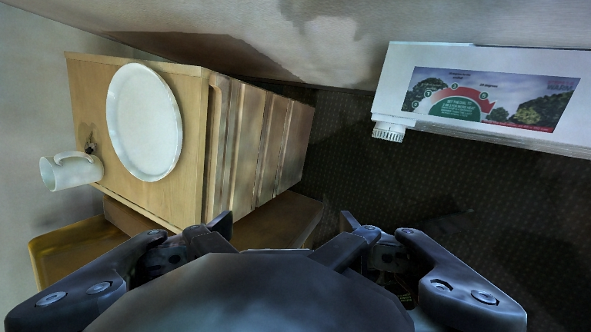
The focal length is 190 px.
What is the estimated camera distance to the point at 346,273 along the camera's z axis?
0.07m

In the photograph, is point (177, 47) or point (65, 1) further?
point (177, 47)

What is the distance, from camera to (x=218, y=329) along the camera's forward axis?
0.063 feet

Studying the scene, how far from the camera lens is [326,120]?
995 mm

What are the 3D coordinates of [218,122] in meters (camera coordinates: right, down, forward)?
(-0.167, -0.094, 0.411)

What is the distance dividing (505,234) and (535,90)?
32.17 inches

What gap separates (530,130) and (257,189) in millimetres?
605

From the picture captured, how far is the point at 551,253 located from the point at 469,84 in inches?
37.53

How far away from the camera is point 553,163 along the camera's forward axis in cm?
69.0

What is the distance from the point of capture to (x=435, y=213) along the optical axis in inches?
34.14

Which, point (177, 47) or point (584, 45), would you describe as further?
point (177, 47)

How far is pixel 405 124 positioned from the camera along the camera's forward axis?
35.2 centimetres

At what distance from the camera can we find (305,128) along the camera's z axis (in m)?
0.88

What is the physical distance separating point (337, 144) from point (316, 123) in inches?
6.20

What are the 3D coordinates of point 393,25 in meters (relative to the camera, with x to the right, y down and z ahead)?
(0.148, -0.212, 0.288)

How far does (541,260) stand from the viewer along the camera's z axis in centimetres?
74.9

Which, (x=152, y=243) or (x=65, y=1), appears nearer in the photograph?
(x=152, y=243)
